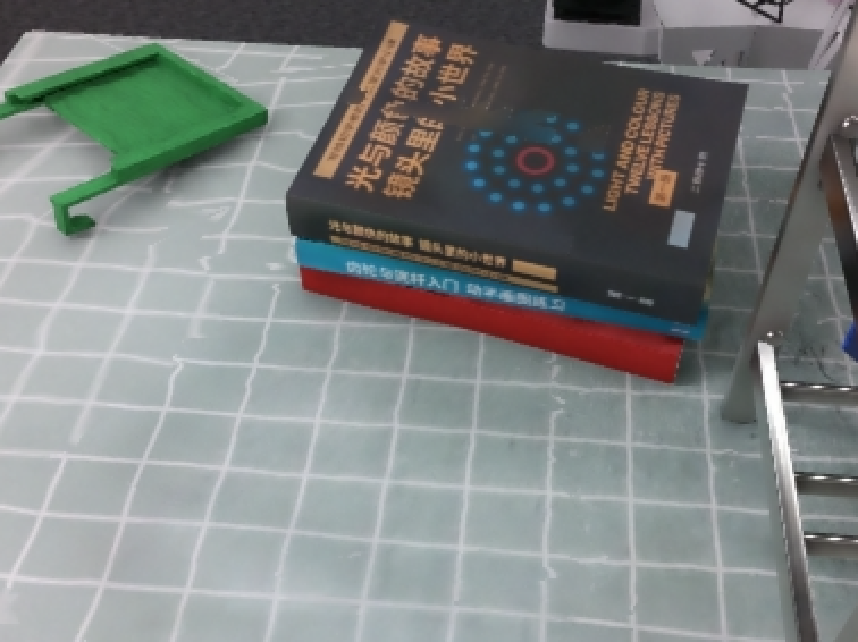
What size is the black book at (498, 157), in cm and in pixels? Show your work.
True size ≈ 25.8 cm
Opposite edges: (327, 121), (723, 206)
Apparent size = sqrt((723 - 327)^2 + (206 - 121)^2) = 405 px
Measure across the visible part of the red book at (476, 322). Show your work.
True size ≈ 25.5 cm
Opposite edges: (302, 290), (678, 360)
Apparent size = sqrt((678 - 302)^2 + (360 - 290)^2) = 382 px
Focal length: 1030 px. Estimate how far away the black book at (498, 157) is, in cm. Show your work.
Distance from the camera = focal length * true size / apparent size = 1030 * 25.8 / 405 = 65.6 cm
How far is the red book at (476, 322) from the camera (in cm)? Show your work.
Distance from the camera = focal length * true size / apparent size = 1030 * 25.5 / 382 = 68.8 cm
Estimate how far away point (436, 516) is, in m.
0.580
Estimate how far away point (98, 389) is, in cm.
63.9
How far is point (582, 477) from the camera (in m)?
0.599
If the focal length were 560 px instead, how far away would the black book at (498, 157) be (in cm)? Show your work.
Distance from the camera = focal length * true size / apparent size = 560 * 25.8 / 405 = 35.7 cm
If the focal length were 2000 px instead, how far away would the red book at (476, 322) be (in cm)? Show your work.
Distance from the camera = focal length * true size / apparent size = 2000 * 25.5 / 382 = 133.5 cm
